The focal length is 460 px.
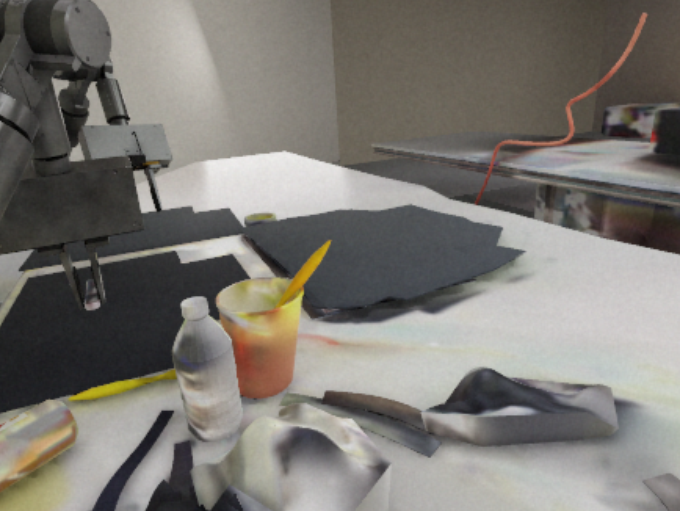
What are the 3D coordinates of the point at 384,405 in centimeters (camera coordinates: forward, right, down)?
(57.2, 5.5, 18.7)

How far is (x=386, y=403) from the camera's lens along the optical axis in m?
0.575

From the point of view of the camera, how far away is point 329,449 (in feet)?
1.203

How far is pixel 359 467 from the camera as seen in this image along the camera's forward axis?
382 mm

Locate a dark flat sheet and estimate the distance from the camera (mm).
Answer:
[368, 242], 1122 mm

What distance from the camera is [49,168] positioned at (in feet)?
1.589

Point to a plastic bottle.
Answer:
(199, 387)

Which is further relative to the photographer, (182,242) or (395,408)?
(182,242)

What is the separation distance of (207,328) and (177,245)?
0.849 meters

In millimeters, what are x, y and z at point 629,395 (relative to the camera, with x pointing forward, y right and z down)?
(575, 353, 172)

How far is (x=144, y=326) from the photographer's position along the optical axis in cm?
80.9

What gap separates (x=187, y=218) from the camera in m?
1.539

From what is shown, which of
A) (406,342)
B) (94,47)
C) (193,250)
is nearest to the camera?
(94,47)

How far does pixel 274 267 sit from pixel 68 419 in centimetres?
59.5

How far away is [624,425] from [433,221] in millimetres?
785

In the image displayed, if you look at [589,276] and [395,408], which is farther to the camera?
[589,276]

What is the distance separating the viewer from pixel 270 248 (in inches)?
44.21

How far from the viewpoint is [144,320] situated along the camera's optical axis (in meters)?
0.833

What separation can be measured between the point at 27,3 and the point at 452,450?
23.78 inches
